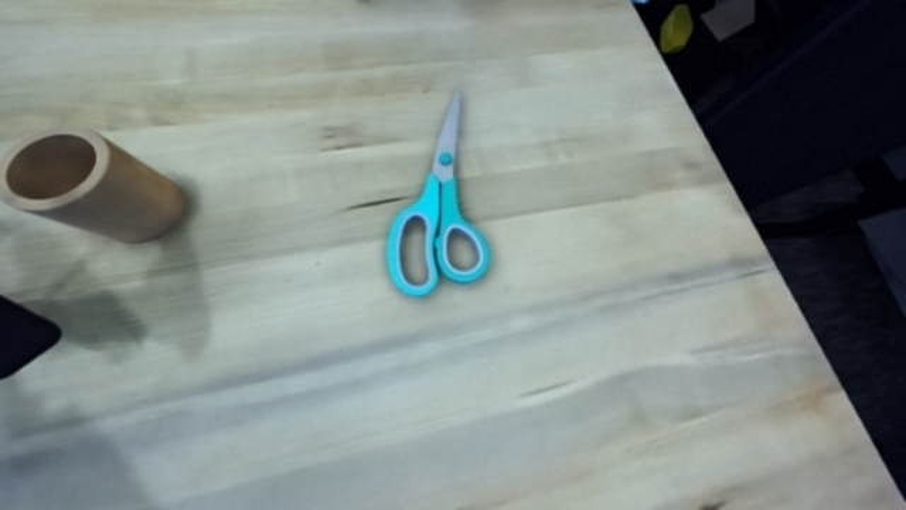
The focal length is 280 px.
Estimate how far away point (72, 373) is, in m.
0.185
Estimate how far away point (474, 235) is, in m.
0.227
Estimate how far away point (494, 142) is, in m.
0.268
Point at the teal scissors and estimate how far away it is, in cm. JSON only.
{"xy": [442, 176], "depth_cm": 24.3}
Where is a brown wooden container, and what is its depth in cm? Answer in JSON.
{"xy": [61, 167], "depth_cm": 18.5}
